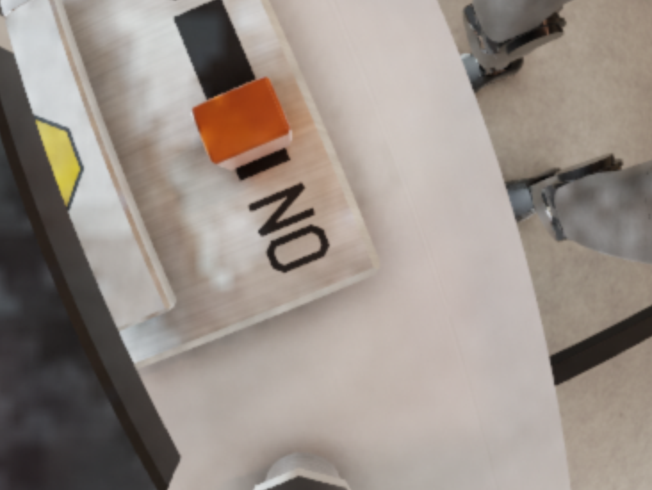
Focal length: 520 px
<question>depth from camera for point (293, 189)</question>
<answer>Roughly 0.112 m.</answer>
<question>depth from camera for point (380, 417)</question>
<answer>Roughly 0.144 m.</answer>
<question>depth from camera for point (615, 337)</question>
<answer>Roughly 0.788 m.</answer>
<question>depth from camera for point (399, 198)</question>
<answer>Roughly 0.138 m.</answer>
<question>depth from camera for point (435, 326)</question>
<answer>Roughly 0.142 m.</answer>
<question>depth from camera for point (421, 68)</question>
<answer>Roughly 0.136 m.</answer>
